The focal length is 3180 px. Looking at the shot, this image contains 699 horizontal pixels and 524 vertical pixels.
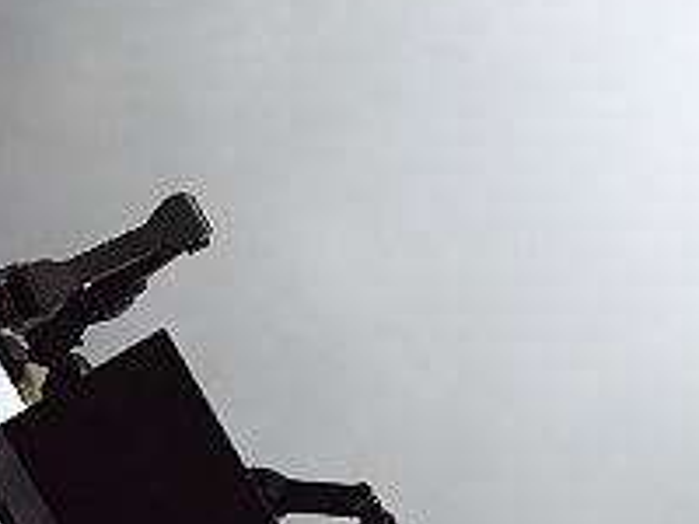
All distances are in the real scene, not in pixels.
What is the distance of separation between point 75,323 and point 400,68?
859mm

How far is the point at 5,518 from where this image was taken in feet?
12.664

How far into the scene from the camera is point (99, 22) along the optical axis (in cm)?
535.6

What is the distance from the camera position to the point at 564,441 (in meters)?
5.389

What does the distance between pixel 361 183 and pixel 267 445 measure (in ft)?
1.550

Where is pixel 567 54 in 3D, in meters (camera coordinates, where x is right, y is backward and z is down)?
(0.368, -5.352, -0.351)

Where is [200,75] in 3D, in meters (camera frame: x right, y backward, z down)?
(-0.249, -5.359, -0.314)

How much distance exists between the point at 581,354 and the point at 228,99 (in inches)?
28.97

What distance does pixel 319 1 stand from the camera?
535.1 centimetres

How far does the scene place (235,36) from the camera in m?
5.355

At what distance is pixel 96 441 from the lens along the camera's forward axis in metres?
4.132

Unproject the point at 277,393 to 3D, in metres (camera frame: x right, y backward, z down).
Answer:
(-0.121, -5.388, 0.222)

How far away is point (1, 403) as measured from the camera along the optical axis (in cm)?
434.3

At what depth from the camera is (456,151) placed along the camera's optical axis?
536.3cm

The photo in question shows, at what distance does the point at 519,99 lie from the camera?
5.357 metres
